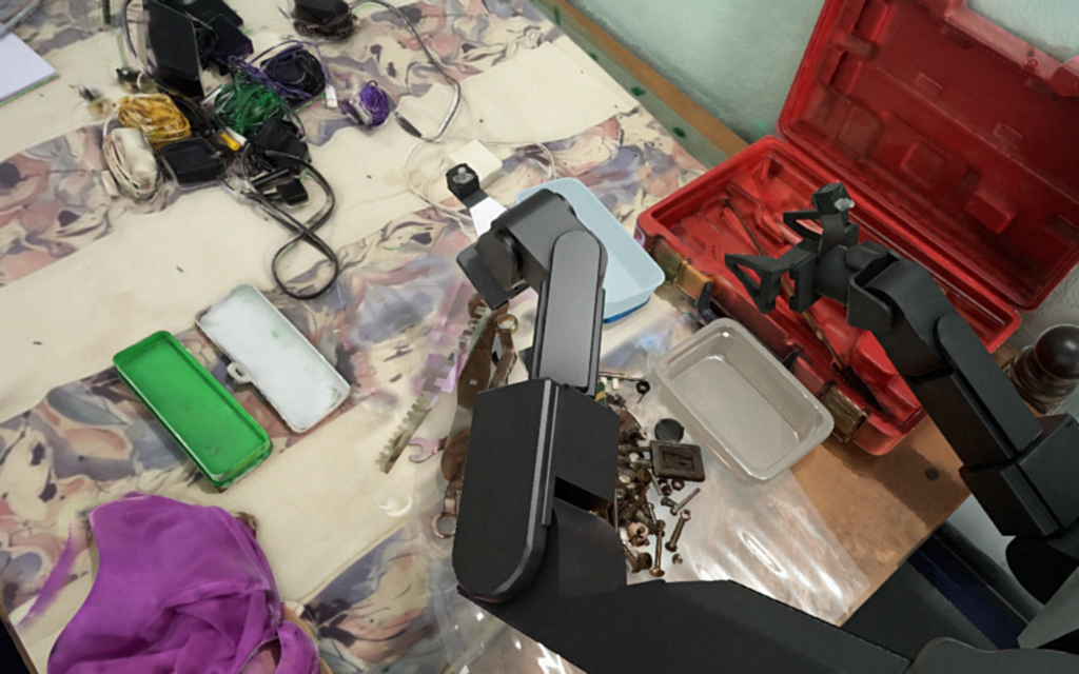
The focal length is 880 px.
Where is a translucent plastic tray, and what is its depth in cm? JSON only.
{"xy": [768, 414], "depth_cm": 103.0}
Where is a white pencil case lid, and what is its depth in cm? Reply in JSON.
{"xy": [279, 357], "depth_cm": 101.3}
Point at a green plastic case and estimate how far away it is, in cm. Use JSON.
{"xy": [139, 365], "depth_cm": 98.4}
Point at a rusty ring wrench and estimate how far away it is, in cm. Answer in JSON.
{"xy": [499, 377], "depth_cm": 101.1}
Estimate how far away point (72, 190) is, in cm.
113.1
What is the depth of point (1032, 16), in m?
0.930
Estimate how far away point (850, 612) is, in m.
0.911
